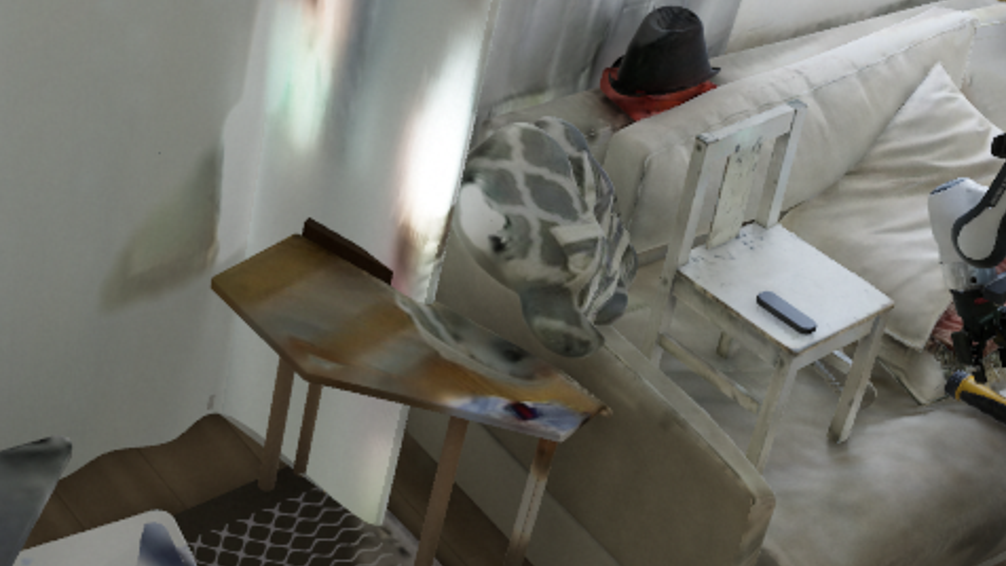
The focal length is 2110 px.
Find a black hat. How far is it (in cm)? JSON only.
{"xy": [671, 36], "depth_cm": 371.3}
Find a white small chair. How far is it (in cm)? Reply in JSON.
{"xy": [759, 250], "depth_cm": 361.0}
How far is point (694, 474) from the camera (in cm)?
334.4
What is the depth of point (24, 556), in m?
3.278
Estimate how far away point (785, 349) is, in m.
3.396
